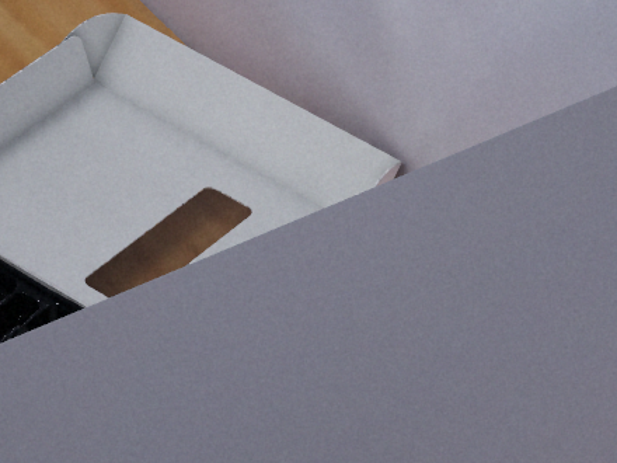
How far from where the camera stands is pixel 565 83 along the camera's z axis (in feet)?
7.128

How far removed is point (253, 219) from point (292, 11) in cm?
17.3

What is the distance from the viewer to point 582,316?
1221 millimetres

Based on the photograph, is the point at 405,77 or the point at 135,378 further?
the point at 405,77

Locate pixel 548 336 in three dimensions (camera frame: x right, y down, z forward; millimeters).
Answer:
(92, 40, 1215)

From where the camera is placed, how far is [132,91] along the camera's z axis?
248.2 cm

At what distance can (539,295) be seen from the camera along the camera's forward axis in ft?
3.917

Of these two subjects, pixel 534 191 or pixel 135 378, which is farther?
pixel 534 191

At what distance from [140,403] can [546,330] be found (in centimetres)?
19.5

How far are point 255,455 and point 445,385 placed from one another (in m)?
0.087

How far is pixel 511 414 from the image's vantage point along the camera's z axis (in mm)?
1234

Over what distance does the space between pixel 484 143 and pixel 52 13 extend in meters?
1.549

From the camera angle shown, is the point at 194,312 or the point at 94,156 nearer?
the point at 194,312

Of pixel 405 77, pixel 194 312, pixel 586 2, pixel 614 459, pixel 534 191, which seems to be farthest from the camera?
pixel 405 77

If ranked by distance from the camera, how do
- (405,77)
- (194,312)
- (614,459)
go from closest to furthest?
(194,312) < (614,459) < (405,77)

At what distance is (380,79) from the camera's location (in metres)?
2.374

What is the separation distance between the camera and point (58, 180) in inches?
94.45

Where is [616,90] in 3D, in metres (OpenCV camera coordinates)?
(0.111, -0.051, 1.142)

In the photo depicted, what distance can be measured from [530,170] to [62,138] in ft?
4.351

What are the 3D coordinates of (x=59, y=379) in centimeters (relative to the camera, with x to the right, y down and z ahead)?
(-8.2, 4.9, 105.0)

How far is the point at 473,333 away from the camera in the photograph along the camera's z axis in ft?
3.880

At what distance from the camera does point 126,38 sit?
97.99 inches

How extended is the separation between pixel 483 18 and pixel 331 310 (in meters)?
1.129
